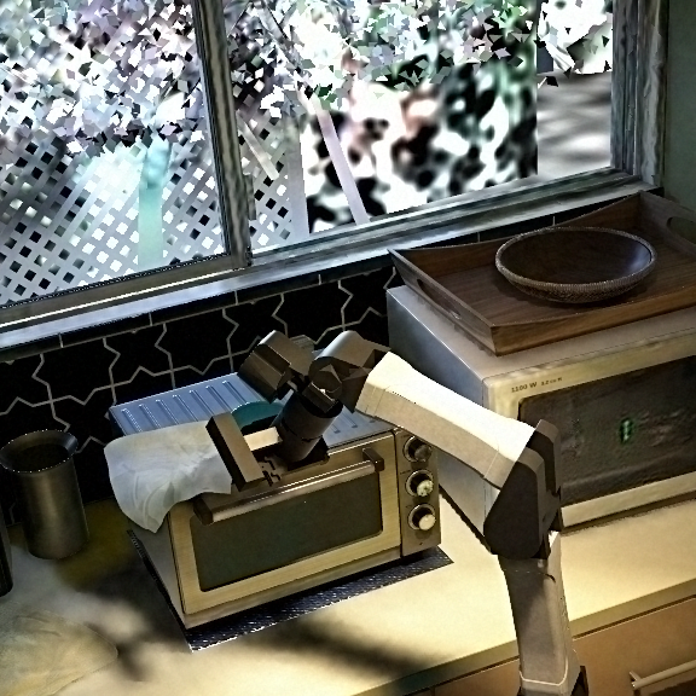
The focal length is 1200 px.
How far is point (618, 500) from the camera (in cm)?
187.5
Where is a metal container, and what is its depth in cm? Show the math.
Position in the image: (50, 532)
Edge pixels: (32, 432), (71, 554)
Apparent size = sqrt((71 - 32)^2 + (554 - 432)^2) = 128 px
Actual size: about 21.3 cm
Distance = focal length * actual size / apparent size = 1200 * 21.3 / 128 = 199.7 cm
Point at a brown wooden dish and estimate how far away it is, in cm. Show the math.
Position in the image: (603, 267)
Edge pixels: (495, 264), (656, 264)
Apparent size = 656 - 495 = 161 px
Actual size: about 24.5 cm
Distance = focal length * actual size / apparent size = 1200 * 24.5 / 161 = 182.6 cm
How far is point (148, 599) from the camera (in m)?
1.87
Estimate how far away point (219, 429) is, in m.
1.39
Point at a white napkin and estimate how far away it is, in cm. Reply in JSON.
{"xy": [163, 452], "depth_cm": 174.7}
